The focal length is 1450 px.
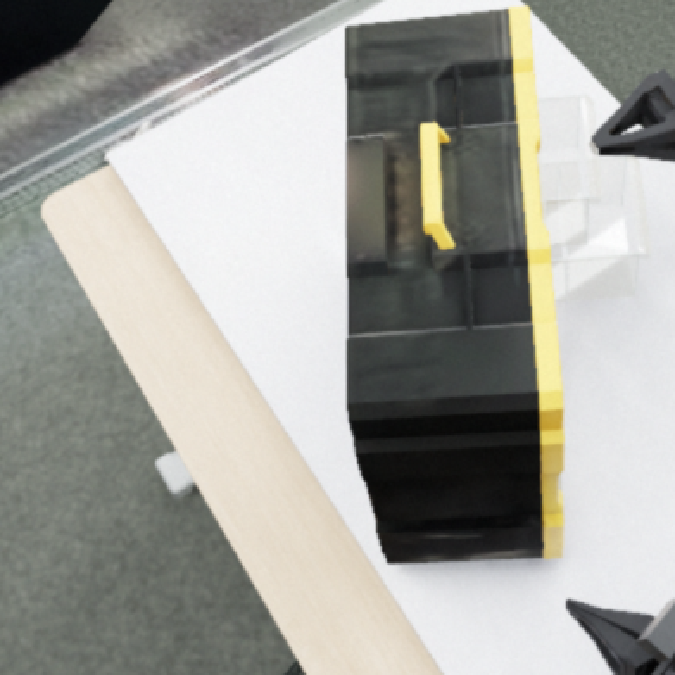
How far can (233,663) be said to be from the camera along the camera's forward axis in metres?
1.990

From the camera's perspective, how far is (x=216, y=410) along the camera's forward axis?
1.473m

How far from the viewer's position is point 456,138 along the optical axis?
118.8 centimetres

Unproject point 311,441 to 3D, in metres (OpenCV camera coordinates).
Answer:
(-0.025, 0.101, 1.416)

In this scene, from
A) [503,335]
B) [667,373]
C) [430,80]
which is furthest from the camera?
[667,373]

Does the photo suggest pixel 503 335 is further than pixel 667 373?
No

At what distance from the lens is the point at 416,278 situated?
1.134 meters

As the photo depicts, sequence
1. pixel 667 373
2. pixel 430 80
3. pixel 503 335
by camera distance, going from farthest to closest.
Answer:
1. pixel 667 373
2. pixel 430 80
3. pixel 503 335

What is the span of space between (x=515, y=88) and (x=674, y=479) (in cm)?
39.4

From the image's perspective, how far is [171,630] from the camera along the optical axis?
202.6cm

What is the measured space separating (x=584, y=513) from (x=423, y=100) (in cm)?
40.7

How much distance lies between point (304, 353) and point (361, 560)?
22.5 cm

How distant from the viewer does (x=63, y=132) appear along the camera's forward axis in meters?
2.526

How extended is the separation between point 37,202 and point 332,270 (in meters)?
1.077

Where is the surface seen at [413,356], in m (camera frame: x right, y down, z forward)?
(0.056, 0.014, 1.089)

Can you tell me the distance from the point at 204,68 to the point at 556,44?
3.453 ft

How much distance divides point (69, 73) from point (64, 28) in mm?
79

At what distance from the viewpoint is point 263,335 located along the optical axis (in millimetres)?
1486

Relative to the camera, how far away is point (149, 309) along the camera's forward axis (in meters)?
1.546

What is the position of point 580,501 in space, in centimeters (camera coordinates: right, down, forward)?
(22.3, 15.1, 134.8)

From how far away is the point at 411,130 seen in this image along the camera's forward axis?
1.209 m
